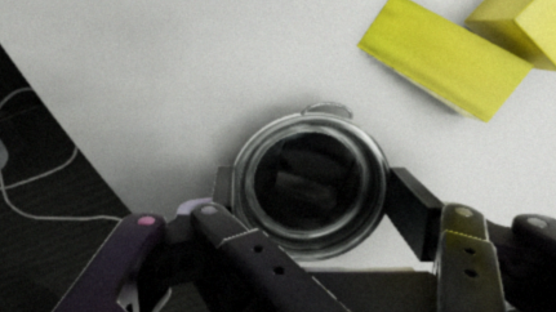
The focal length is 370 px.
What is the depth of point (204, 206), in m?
0.118
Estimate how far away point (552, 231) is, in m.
0.105
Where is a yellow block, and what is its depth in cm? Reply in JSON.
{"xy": [413, 52], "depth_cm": 15.7}
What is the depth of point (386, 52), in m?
0.160
